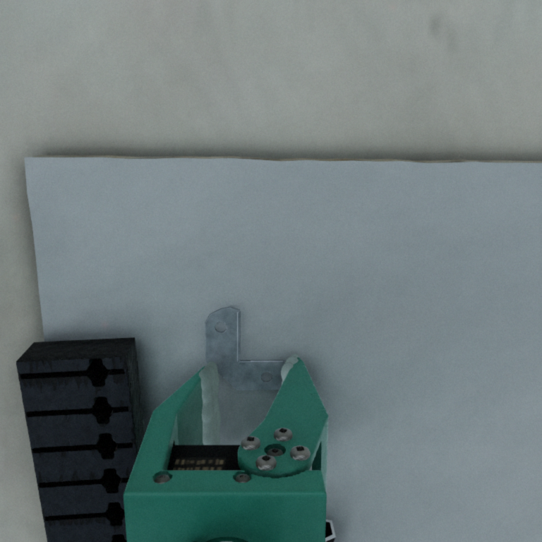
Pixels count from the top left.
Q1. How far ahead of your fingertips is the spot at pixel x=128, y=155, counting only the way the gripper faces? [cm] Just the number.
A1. 1.1

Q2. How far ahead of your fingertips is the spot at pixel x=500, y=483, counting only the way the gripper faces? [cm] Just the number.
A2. 1.0

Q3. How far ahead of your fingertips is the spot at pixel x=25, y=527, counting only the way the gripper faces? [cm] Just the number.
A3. 1.3

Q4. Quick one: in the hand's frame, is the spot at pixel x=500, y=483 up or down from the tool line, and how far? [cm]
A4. down by 4.4

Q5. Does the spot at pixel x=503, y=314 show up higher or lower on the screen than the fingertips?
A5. Higher

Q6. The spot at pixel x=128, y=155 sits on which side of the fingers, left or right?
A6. left

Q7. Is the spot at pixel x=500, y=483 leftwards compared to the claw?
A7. No

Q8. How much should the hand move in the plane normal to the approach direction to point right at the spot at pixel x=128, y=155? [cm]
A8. left by 5.0, then up by 9.5

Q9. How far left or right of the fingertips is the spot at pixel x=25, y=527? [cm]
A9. left by 10.8

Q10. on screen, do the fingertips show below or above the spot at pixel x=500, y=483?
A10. Above

